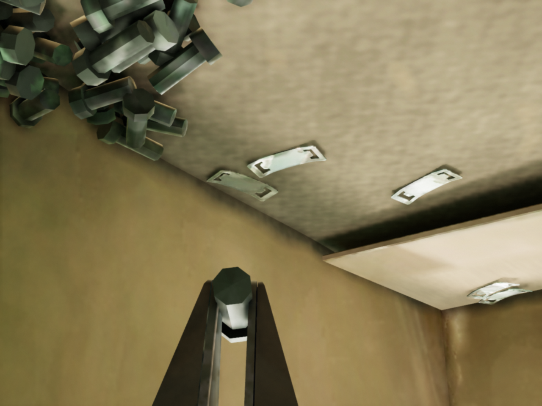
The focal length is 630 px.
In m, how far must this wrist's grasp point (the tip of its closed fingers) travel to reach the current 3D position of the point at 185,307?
0.127

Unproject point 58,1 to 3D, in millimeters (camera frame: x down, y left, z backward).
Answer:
(-54, 57, -169)

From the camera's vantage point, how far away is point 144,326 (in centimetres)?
21.0

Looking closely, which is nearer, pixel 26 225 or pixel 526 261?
pixel 26 225

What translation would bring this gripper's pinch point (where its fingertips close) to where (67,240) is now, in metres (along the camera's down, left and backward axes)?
(-0.002, 0.055, -0.082)

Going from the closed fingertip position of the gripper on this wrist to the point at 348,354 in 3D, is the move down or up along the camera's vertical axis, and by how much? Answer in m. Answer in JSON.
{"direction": "down", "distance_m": 0.060}

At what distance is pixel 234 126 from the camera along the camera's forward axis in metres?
0.221

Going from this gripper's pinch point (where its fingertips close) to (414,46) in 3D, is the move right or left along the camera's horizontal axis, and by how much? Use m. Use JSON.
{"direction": "right", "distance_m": 0.047}

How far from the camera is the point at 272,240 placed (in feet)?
0.920

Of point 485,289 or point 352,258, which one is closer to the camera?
point 352,258

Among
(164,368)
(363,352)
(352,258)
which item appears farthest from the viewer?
(363,352)

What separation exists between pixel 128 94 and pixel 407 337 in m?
0.241

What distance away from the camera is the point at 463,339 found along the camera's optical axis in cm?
37.7

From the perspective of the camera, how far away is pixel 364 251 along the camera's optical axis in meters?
0.283

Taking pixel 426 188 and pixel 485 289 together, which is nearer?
pixel 426 188

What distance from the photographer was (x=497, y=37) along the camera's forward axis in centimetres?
18.1

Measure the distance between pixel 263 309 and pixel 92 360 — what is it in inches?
4.31

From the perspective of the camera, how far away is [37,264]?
176 millimetres

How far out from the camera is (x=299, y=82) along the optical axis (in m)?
0.199

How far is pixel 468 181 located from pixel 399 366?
0.132 m

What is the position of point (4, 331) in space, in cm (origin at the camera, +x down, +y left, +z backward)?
(3.3, 6.8, -16.2)

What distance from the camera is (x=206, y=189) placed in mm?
256

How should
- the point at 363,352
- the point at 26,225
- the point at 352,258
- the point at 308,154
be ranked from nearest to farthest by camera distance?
the point at 26,225 → the point at 308,154 → the point at 352,258 → the point at 363,352

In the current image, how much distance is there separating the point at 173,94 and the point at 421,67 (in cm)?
7.8

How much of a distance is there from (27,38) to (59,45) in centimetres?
1.5

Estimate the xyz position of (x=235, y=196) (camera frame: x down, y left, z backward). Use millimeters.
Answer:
(-3, 15, -267)

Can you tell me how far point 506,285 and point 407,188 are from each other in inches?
4.15
